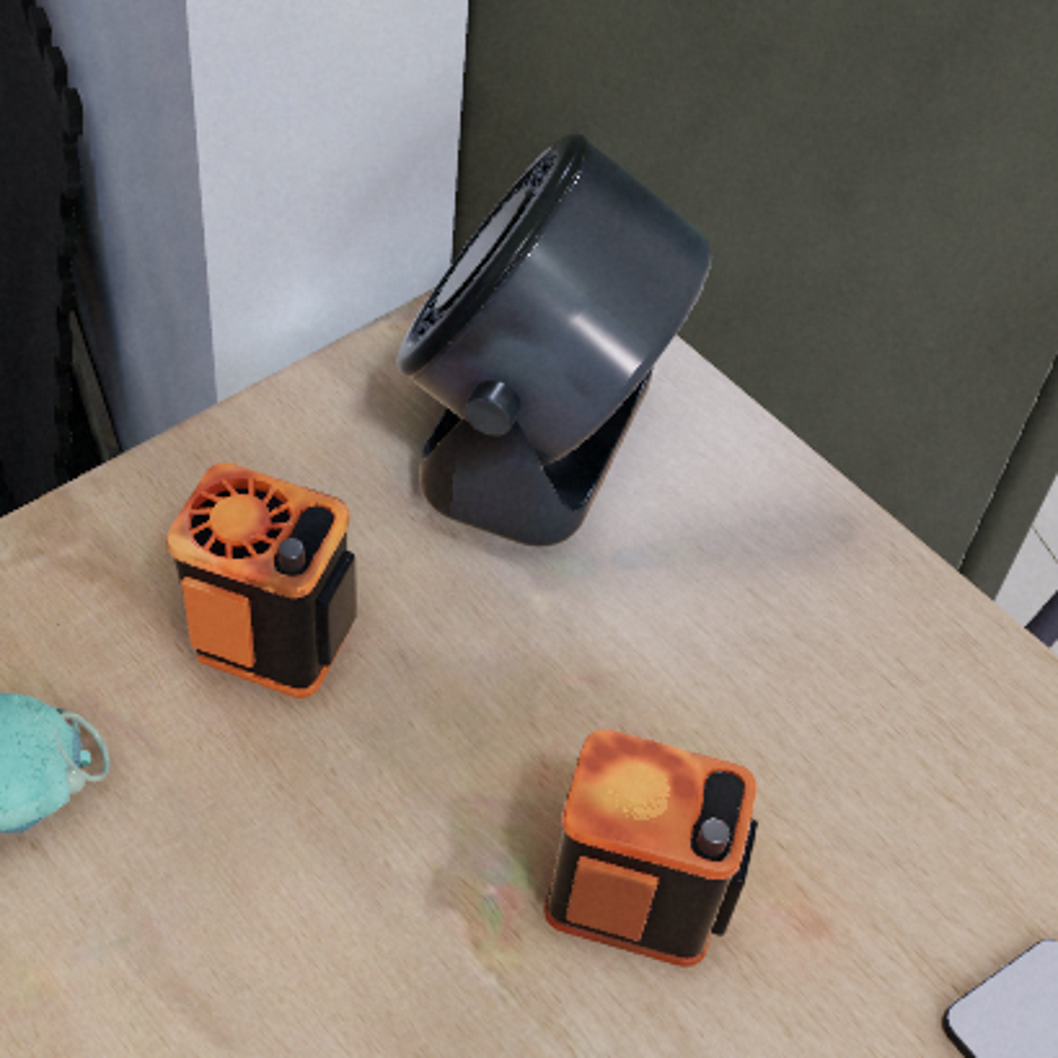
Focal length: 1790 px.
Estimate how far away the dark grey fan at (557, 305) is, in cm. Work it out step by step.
Actual size ≈ 19.8 cm
Endpoints: (448, 519), (626, 171)
Size in the image = √((626 − 448)² + (519 − 171)²) = 391 px
Depth = focal length × actual size ÷ size in the image = 1790 × 19.8 ÷ 391 = 90.6 cm
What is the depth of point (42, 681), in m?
0.904
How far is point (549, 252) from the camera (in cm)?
82.8
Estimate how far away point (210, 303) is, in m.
1.035
